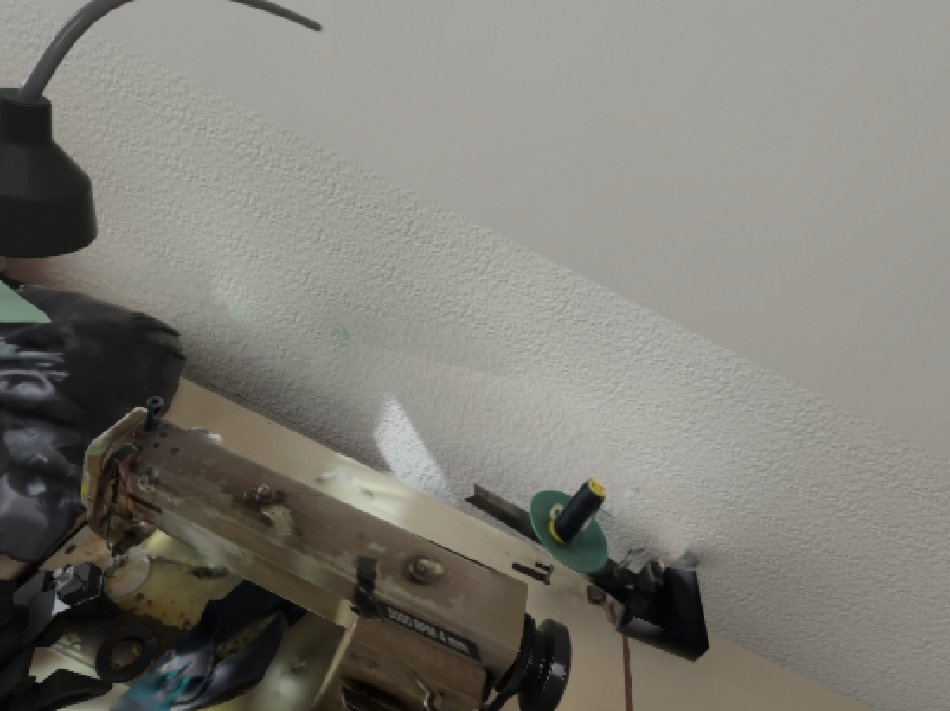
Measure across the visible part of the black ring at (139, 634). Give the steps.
Physical size: about 5.4 cm
Opposite edges: (108, 636), (143, 671)
Size in pixels = sqrt((143 - 108)^2 + (671 - 636)^2) = 49 px
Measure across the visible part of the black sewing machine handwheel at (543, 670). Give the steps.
Physical size: about 4.1 cm
Opposite edges: (527, 665), (569, 678)
Size in pixels = sqrt((569 - 527)^2 + (678 - 665)^2) = 44 px
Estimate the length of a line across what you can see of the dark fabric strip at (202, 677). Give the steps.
Physical size: about 8.7 cm
Opposite edges: (169, 647), (227, 700)
Size in pixels = sqrt((227 - 169)^2 + (700 - 647)^2) = 79 px
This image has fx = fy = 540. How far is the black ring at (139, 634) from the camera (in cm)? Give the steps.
Depth = focal length * physical size / size in pixels = 540 * 5.4 / 49 = 59.5 cm
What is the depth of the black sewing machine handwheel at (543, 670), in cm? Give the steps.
Depth = focal length * physical size / size in pixels = 540 * 4.1 / 44 = 50.3 cm
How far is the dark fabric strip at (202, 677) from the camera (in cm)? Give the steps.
Depth = focal length * physical size / size in pixels = 540 * 8.7 / 79 = 59.5 cm
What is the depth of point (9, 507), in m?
0.619
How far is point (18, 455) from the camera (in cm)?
63.3
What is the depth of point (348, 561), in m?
0.514
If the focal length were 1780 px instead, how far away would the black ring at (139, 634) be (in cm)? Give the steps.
Depth = focal length * physical size / size in pixels = 1780 * 5.4 / 49 = 196.2 cm
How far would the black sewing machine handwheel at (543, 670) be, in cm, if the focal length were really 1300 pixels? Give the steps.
Depth = focal length * physical size / size in pixels = 1300 * 4.1 / 44 = 121.1 cm
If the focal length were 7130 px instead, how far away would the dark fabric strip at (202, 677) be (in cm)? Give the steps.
Depth = focal length * physical size / size in pixels = 7130 * 8.7 / 79 = 785.2 cm
